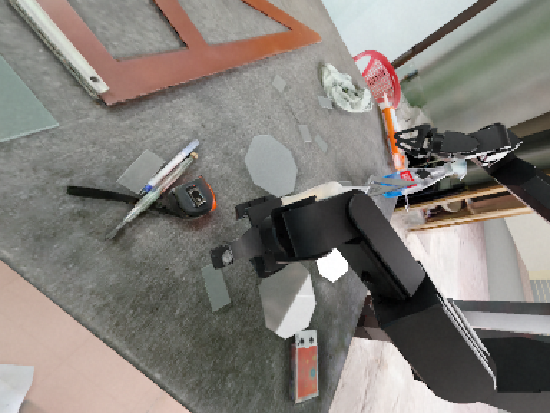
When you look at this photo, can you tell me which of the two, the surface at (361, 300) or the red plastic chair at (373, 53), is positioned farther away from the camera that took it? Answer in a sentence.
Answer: Of the surface at (361, 300) and the red plastic chair at (373, 53), the camera is farther from the red plastic chair at (373, 53).
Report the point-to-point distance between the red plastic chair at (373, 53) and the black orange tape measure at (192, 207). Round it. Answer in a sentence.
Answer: The segment joining the red plastic chair at (373, 53) and the black orange tape measure at (192, 207) has a length of 75 inches.
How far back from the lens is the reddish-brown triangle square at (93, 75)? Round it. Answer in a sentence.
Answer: In camera coordinates, the reddish-brown triangle square at (93, 75) has a depth of 14 inches.
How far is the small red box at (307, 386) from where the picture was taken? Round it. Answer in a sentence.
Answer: The photo places the small red box at (307, 386) at a depth of 17 inches.
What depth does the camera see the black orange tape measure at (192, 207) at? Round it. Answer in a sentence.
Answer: The black orange tape measure at (192, 207) appears at a camera distance of 15 inches.
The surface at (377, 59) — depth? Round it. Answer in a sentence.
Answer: The depth of the surface at (377, 59) is 67 inches.
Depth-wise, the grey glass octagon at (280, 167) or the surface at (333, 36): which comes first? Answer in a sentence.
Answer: Between the surface at (333, 36) and the grey glass octagon at (280, 167), the nearer to the camera turns out to be the grey glass octagon at (280, 167).
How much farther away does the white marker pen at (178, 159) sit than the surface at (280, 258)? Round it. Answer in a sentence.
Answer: The range offset of the white marker pen at (178, 159) beyond the surface at (280, 258) is 3 inches.
